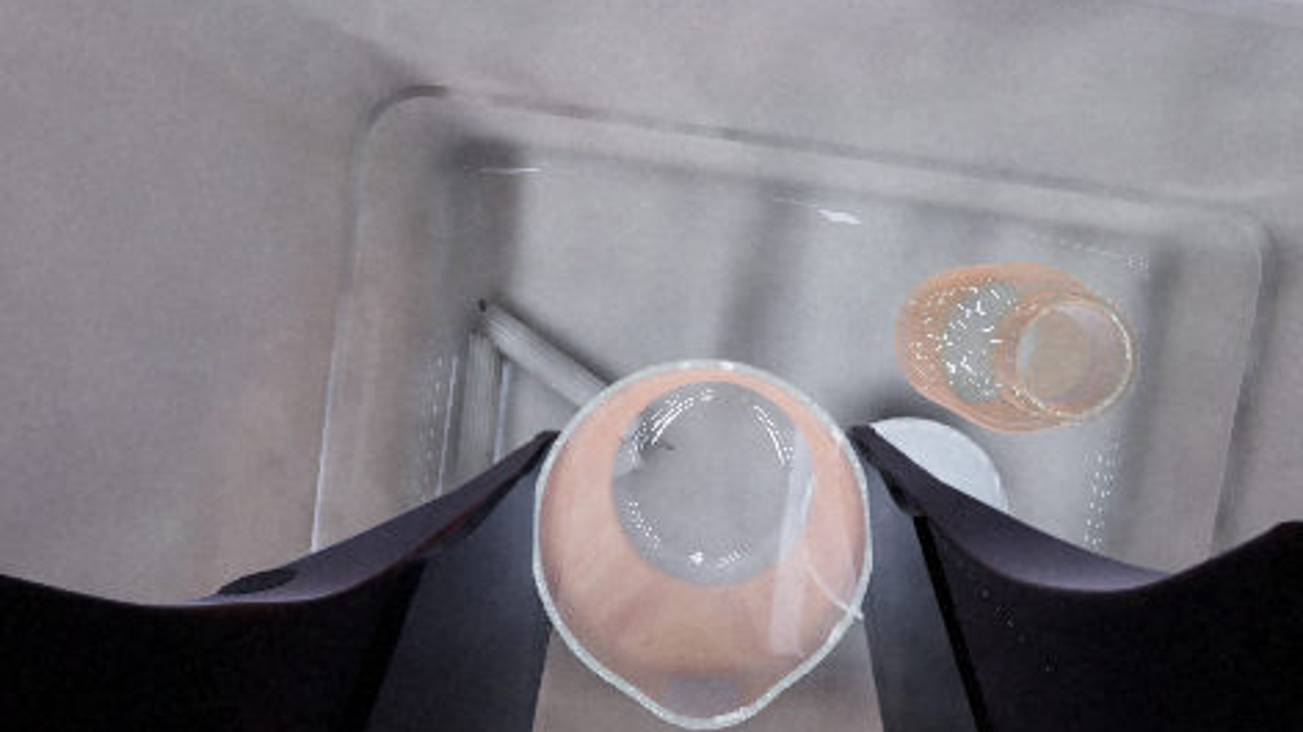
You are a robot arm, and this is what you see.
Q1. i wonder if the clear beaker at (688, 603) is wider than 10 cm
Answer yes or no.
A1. no

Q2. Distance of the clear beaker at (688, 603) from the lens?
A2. 16.4 cm

